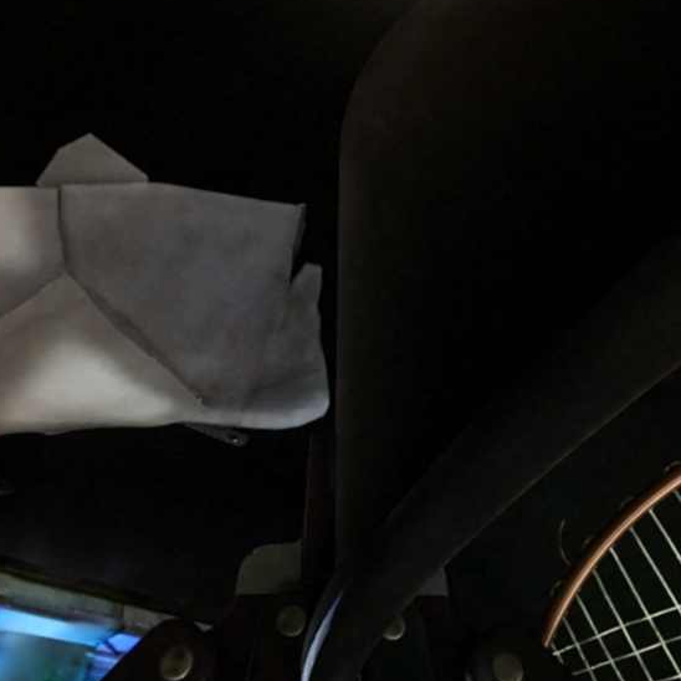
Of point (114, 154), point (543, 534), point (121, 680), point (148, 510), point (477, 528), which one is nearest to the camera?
point (477, 528)

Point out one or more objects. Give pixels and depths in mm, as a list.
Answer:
- paper napkin (70, 352): 356 mm
- badminton racket (587, 559): 154 mm

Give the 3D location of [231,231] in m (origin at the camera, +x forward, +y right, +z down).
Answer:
(0.344, -0.076, -0.076)

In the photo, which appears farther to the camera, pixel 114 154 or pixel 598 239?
pixel 114 154

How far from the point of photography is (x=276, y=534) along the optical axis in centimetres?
64.0

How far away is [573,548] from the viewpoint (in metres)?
0.23

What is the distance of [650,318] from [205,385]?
1.363ft

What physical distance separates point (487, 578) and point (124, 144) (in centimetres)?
32.8

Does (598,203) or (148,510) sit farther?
(148,510)

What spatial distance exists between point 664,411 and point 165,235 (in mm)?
322

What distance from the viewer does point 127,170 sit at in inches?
12.58

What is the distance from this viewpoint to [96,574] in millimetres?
617

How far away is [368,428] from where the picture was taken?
0.255 ft

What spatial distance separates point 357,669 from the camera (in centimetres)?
6.1

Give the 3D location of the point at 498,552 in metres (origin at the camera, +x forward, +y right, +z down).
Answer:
(0.213, 0.070, 0.094)

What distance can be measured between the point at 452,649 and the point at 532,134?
3.24 inches

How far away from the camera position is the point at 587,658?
0.636 feet

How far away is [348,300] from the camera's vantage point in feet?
0.41
